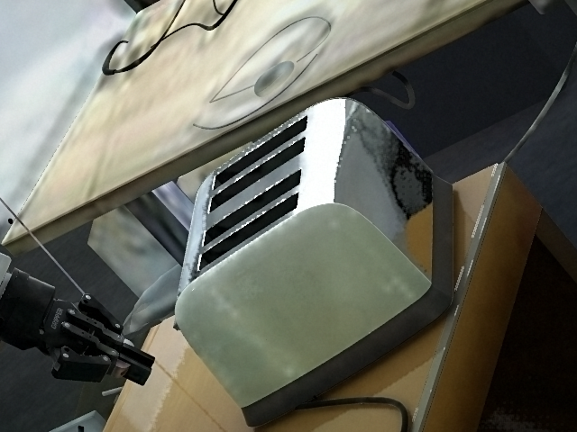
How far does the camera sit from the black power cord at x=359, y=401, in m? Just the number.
2.4
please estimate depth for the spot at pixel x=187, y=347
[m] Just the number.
2.8
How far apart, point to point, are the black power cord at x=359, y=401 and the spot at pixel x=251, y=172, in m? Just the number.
0.3
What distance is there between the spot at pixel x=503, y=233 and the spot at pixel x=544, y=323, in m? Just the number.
0.2
